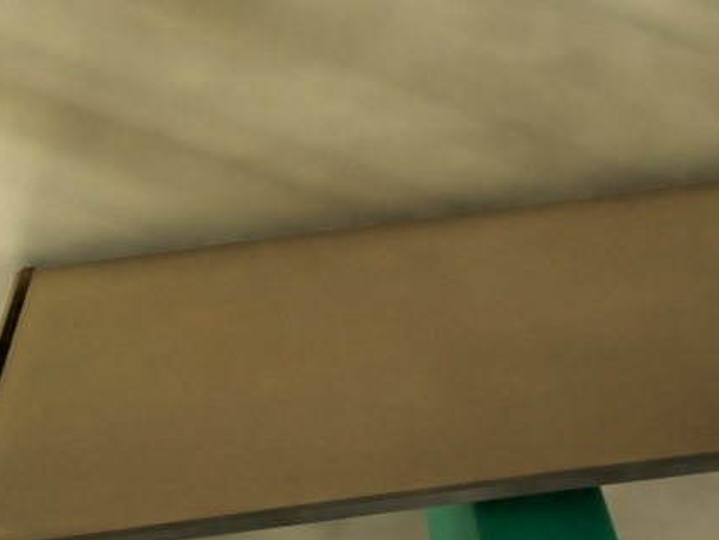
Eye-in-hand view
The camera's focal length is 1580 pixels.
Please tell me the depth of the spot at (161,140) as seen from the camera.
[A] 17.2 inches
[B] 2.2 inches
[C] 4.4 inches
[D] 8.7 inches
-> D
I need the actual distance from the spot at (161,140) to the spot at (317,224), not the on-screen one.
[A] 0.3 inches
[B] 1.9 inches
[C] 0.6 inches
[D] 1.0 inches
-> D
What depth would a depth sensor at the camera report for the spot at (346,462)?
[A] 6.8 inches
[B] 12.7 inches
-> A
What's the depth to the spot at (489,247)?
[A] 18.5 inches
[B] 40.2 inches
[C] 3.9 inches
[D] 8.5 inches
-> D
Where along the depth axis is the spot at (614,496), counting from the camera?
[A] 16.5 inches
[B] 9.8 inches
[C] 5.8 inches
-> B
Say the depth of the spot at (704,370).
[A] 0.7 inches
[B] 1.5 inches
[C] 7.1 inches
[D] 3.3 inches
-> C
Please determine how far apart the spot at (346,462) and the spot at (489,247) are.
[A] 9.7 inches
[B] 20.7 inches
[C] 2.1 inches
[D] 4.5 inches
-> C
